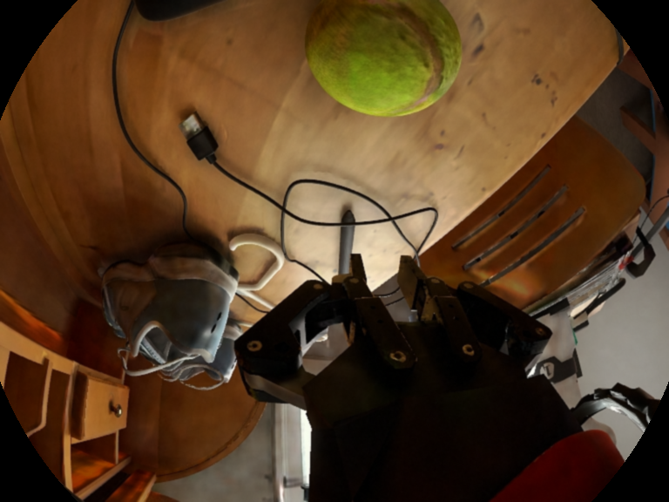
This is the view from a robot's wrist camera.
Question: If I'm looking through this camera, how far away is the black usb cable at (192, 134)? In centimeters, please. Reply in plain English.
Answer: The black usb cable at (192, 134) has a depth from the camera of 12.3 cm.

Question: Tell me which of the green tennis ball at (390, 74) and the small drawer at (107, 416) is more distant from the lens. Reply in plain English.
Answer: For the green tennis ball at (390, 74) versus the small drawer at (107, 416), the deeper object is the small drawer.

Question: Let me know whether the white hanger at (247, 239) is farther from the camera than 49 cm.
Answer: No

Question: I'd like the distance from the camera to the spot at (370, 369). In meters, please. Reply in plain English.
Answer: Looking through the camera, the spot at (370, 369) is about 0.072 m away.

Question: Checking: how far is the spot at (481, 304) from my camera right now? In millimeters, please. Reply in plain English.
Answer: Looking through the camera, the spot at (481, 304) is about 108 mm away.

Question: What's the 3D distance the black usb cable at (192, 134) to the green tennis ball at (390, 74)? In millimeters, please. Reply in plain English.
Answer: The vector from the black usb cable at (192, 134) to the green tennis ball at (390, 74) has a length of 122 mm.

